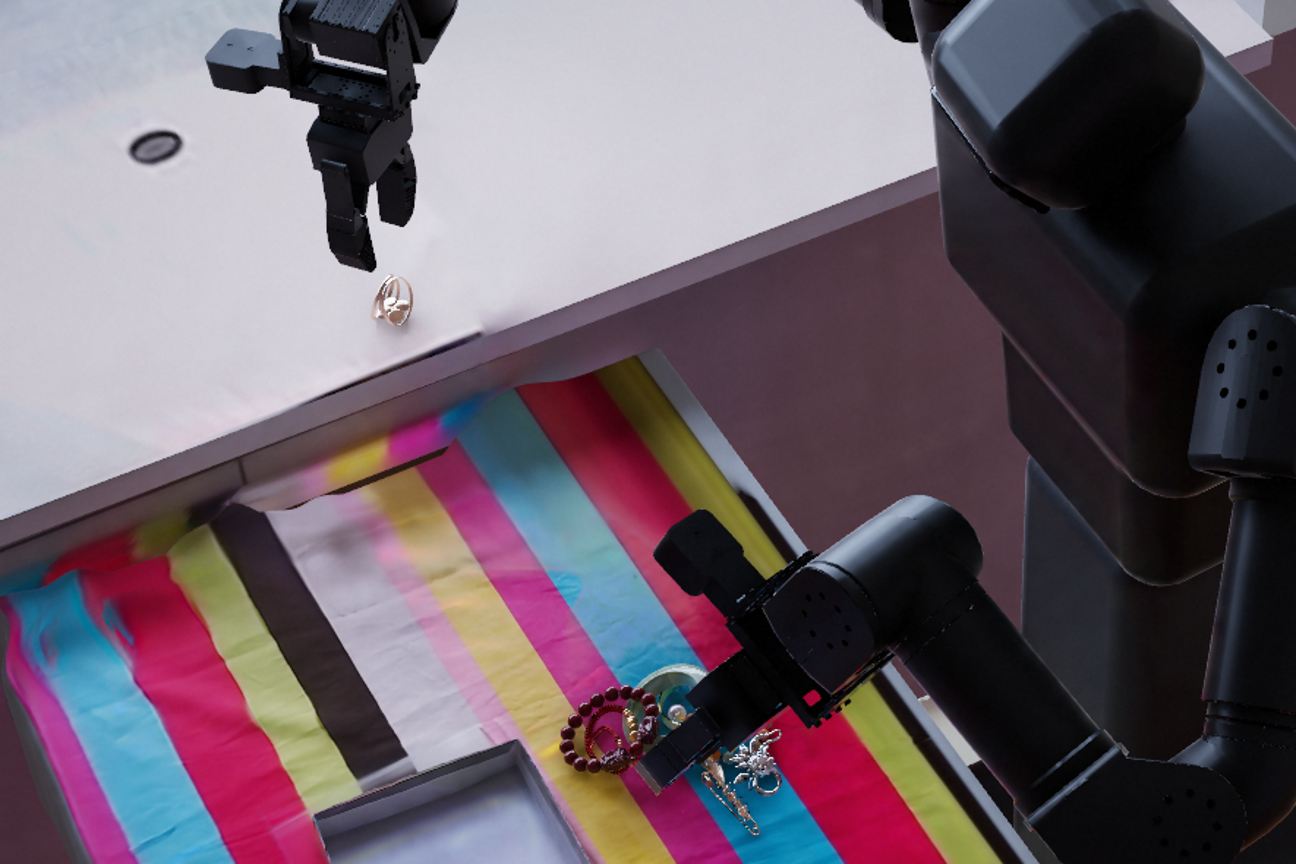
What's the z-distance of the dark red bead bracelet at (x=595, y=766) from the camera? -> 2.5 m
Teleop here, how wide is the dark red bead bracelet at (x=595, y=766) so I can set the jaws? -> 0.1 m
